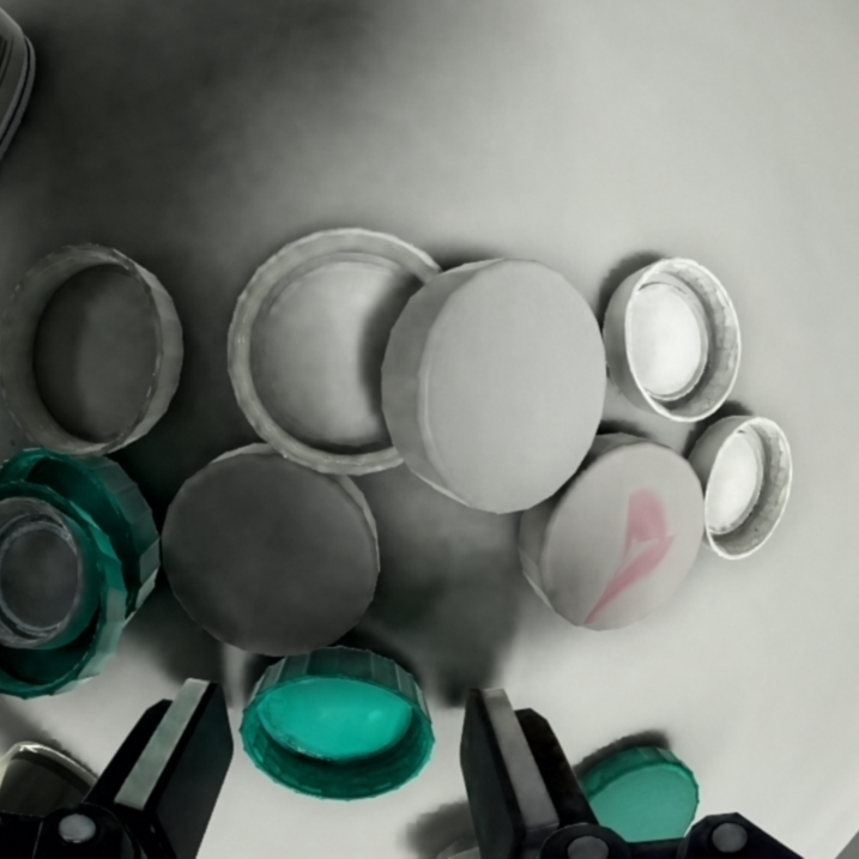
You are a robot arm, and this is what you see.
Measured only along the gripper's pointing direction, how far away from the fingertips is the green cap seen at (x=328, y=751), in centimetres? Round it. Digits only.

1

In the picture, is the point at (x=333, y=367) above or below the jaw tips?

above

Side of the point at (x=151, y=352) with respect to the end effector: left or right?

left

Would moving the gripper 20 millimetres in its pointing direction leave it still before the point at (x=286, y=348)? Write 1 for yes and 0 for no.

0

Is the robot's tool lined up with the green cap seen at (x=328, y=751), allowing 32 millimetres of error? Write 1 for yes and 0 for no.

1

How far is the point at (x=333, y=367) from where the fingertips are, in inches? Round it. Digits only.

3

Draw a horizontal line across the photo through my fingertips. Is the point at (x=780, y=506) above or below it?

above

